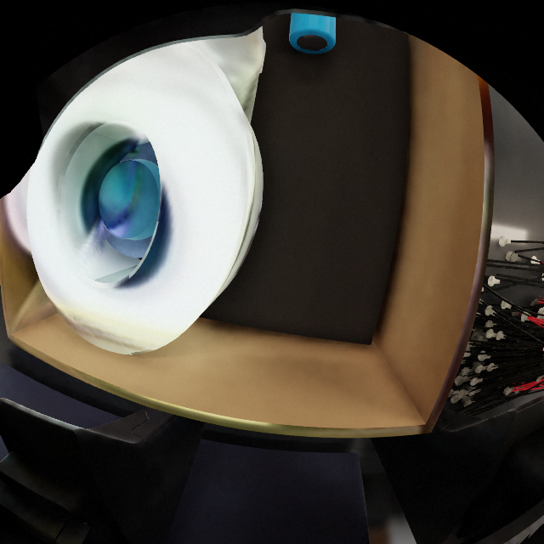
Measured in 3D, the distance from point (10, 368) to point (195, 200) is 9 inches.
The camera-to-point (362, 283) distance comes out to 3 inches.
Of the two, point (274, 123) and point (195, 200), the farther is point (274, 123).
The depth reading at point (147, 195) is 3 inches.
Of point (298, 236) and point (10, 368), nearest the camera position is point (298, 236).
